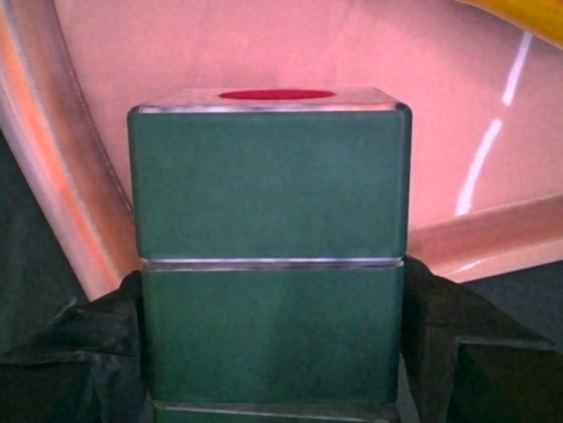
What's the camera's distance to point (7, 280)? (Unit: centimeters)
The scene depth at point (7, 280) is 17.5 centimetres.

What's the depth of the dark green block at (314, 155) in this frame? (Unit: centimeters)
The scene depth at the dark green block at (314, 155) is 8.1 centimetres.

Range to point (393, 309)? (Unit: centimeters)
Point (393, 309) has a depth from the camera of 8.7 centimetres.

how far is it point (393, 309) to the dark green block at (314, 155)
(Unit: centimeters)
The dark green block at (314, 155) lies at a distance from point (393, 309) of about 2.5 centimetres.

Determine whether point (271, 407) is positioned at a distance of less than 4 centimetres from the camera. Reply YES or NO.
NO

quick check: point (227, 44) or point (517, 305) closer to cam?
Comparing how far point (227, 44) and point (517, 305) are from the camera, the nearer is point (227, 44).

